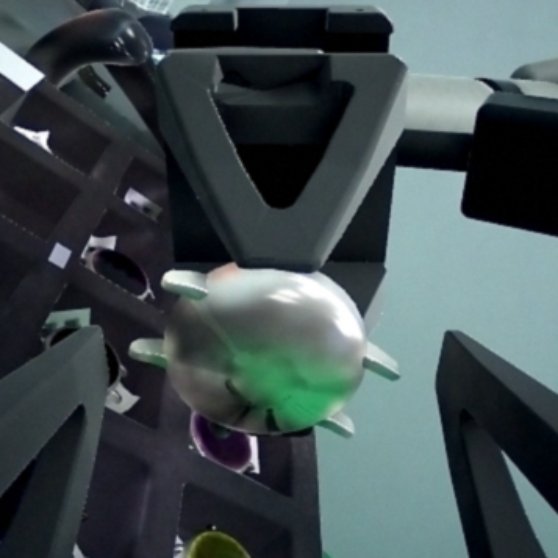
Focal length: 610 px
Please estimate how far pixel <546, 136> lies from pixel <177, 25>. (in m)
~0.118 m.
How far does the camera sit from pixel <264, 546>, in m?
~0.286 m.
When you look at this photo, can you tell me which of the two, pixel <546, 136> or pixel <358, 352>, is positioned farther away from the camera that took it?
Pixel <546, 136>.
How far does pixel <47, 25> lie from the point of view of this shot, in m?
~0.577 m.
